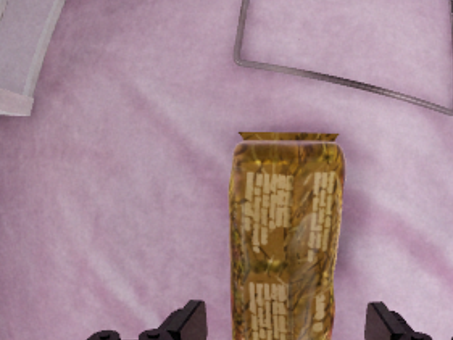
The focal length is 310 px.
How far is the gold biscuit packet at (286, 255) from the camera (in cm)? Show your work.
Actual span ≈ 4.9 cm
Endpoints: (229, 251), (335, 260)
Span in pixels = √((335 - 229)² + (260 - 251)²) = 106 px
Distance = focal length · actual span / span in pixels = 310 · 4.9 / 106 = 14.3 cm
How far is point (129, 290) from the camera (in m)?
0.193
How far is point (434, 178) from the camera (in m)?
0.177
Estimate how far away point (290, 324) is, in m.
0.138
